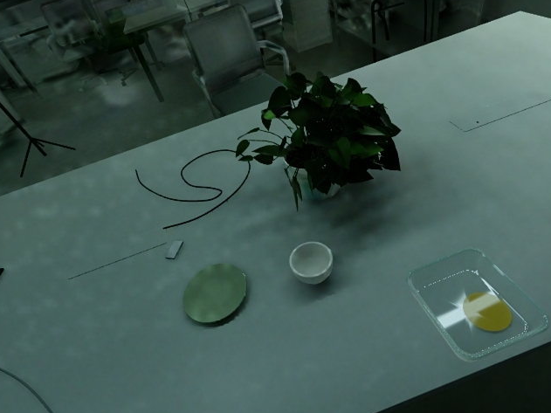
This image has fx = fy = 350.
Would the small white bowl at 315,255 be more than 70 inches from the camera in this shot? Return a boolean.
false
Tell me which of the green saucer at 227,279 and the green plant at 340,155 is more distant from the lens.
the green saucer
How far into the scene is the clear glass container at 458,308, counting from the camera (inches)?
27.2 inches
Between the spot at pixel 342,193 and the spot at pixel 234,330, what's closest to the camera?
the spot at pixel 234,330
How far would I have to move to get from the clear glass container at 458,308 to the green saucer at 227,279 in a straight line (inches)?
19.9 inches
